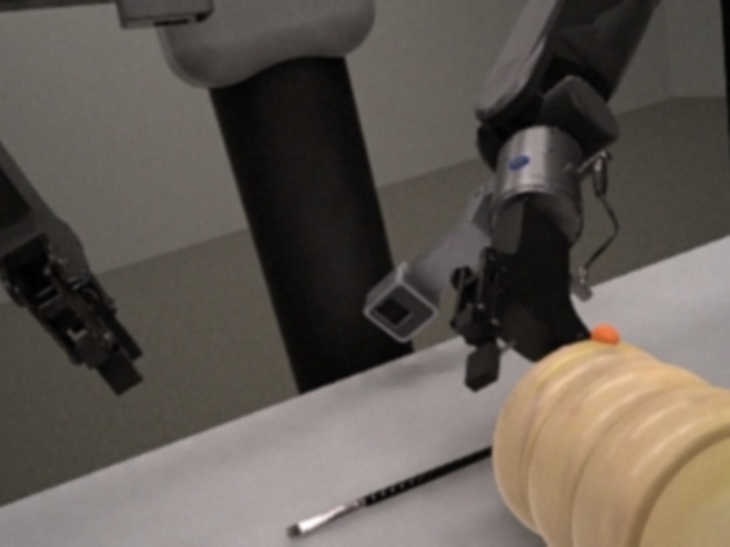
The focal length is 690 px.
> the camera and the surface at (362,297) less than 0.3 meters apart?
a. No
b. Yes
a.
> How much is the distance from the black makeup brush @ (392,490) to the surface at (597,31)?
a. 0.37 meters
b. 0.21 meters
a.
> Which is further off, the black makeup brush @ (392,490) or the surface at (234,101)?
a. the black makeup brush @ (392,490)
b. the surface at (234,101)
b.
